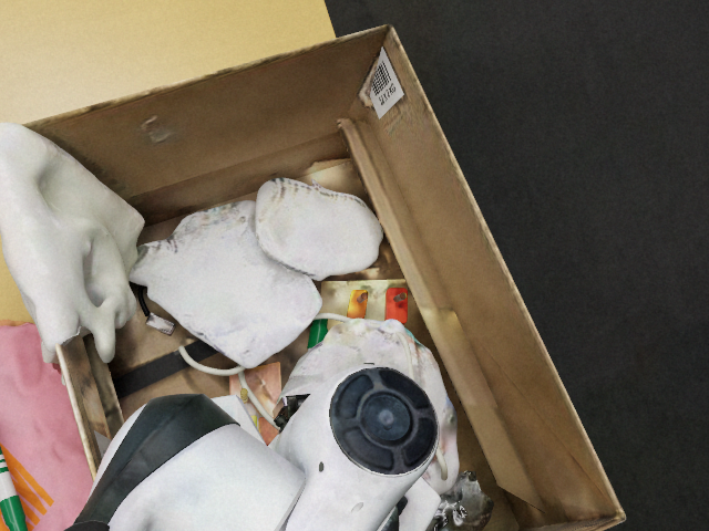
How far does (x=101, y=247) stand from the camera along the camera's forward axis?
0.753 m

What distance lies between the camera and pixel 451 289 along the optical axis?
2.775 feet

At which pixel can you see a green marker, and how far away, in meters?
(9, 497), 0.822 meters

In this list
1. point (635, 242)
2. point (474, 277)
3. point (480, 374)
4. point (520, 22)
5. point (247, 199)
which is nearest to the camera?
point (474, 277)

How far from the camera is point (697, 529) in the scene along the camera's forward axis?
168.0cm

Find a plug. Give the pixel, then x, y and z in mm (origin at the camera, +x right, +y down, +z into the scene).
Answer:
(163,326), at (-201, 65, 909)

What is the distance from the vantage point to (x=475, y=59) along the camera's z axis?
198.7 centimetres

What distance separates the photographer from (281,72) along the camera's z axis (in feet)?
2.541

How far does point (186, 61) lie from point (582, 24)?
4.242 feet

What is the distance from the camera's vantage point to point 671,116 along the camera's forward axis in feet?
6.548

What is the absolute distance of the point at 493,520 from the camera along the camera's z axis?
893 millimetres

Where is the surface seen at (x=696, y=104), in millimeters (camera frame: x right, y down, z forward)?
(784, -370, 2015)

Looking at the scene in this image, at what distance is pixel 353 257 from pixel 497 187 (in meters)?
1.020

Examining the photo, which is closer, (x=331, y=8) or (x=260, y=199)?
(x=260, y=199)

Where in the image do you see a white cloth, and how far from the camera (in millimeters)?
(22, 173), 689 millimeters

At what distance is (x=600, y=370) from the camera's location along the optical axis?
1767mm

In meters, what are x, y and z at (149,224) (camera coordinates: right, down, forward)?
(-0.227, -0.046, 0.951)

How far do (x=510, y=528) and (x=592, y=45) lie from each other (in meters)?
1.441

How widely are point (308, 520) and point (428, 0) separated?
5.640ft

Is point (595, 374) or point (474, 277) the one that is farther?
point (595, 374)
